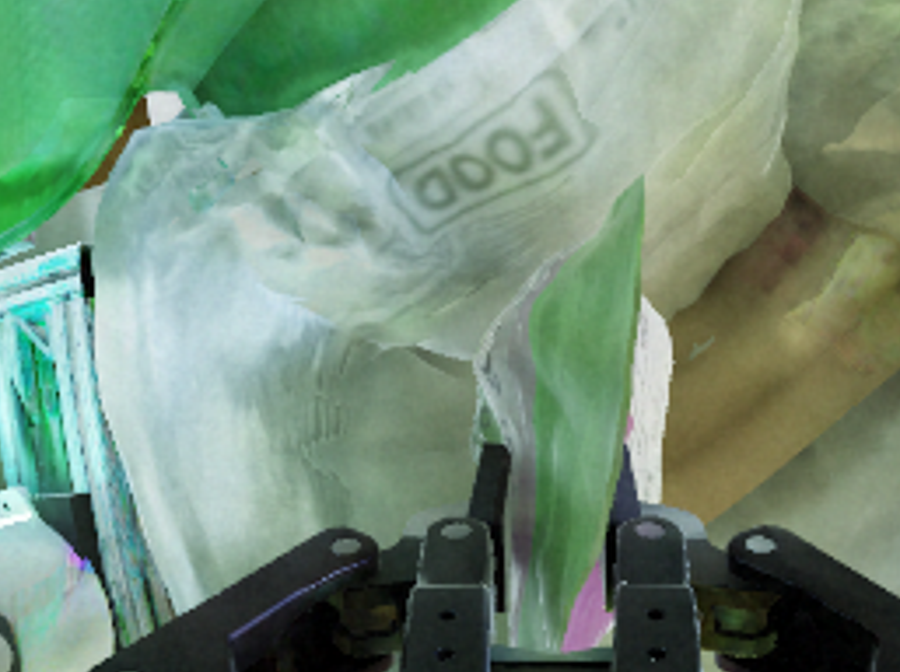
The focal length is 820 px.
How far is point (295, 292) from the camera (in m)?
0.17
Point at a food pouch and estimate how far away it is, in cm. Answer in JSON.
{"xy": [565, 404], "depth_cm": 14.4}
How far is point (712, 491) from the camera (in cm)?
31.6
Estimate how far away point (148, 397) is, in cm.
14.6
